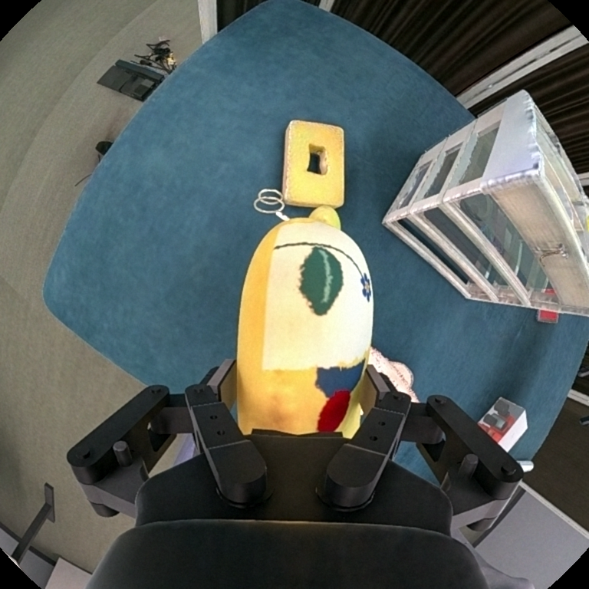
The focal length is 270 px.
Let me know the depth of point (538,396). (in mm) 489 mm
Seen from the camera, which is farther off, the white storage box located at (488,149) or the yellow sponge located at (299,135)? the yellow sponge
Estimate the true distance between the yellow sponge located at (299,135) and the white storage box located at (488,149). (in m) 0.217 m
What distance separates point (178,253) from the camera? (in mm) 308 mm
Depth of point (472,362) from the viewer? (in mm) 409 mm
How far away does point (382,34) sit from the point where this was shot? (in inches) 18.7 in
